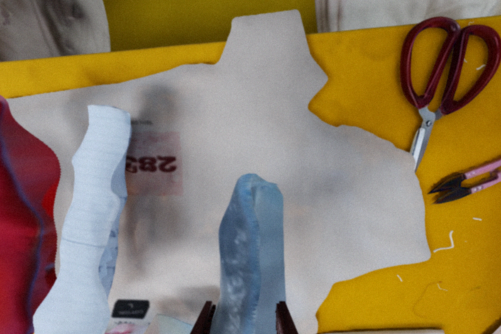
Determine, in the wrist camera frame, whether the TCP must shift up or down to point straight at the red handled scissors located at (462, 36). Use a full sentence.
To point right at the red handled scissors located at (462, 36), the image-frame shift for the gripper is up.
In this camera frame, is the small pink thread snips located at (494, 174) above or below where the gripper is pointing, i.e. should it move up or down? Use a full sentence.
Judging by the wrist camera, the tool tip reaches alignment with the small pink thread snips located at (494, 174) by moving up.
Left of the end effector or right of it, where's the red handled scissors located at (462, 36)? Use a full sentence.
To reach the red handled scissors located at (462, 36), the hand has to go right.
